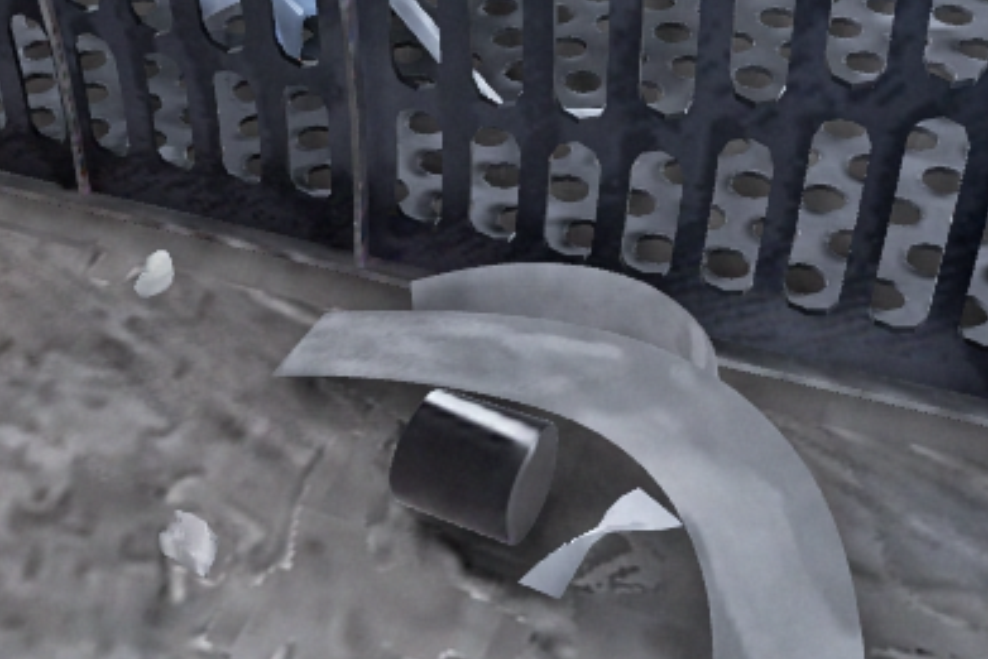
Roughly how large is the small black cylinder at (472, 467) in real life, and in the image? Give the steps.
Physical size ~ 2.1 cm
Edge pixels: (452, 522), (496, 404)
Size in pixels = sqrt((496 - 452)**2 + (522 - 404)**2) = 126 px
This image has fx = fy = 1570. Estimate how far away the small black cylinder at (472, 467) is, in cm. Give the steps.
Depth = focal length * physical size / size in pixels = 1570 * 2.1 / 126 = 26.2 cm
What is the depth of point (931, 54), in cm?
35.1
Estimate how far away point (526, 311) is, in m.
0.300
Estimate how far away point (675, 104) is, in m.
0.345
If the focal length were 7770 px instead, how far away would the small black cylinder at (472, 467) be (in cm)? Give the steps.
Depth = focal length * physical size / size in pixels = 7770 * 2.1 / 126 = 129.5 cm
